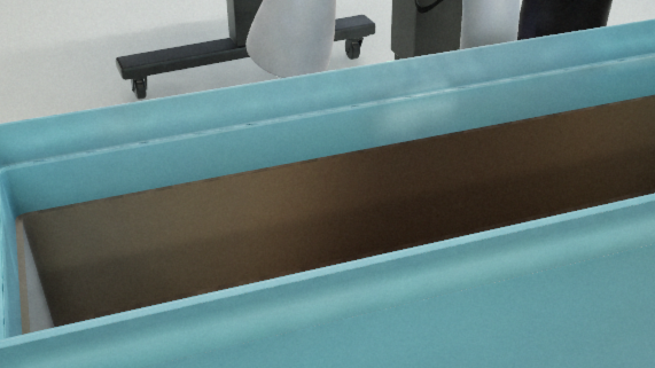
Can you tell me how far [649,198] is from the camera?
203mm

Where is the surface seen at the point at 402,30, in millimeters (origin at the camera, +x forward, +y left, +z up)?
(1073, -94, 193)

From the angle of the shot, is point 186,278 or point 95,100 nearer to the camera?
point 186,278

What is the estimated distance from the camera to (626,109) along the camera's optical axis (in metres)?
0.303

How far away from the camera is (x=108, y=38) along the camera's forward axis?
2.150m

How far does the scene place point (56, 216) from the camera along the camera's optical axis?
0.249 m

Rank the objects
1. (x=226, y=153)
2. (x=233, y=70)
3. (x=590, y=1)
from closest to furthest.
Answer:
(x=226, y=153), (x=590, y=1), (x=233, y=70)

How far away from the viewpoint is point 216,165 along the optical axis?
262mm

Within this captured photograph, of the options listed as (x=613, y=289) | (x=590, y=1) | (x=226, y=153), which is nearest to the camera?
(x=613, y=289)

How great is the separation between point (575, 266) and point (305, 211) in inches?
3.67

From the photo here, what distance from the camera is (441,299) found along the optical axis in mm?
205

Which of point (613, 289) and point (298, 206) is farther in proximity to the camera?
point (298, 206)

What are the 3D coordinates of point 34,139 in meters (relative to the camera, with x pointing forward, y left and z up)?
(0.245, 0.085, 0.013)

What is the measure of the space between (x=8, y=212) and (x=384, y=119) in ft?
0.386

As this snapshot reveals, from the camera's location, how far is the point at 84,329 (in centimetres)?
16.7

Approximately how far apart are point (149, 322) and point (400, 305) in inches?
2.38

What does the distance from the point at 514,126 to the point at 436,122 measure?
2.9 centimetres

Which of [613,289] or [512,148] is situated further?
[512,148]

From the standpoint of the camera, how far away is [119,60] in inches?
71.03

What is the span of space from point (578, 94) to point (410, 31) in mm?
774

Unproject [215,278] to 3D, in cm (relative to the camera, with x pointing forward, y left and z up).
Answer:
(27.4, 3.6, -3.0)

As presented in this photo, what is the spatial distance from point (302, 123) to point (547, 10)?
1.673 feet

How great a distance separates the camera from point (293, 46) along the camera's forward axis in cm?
35.4
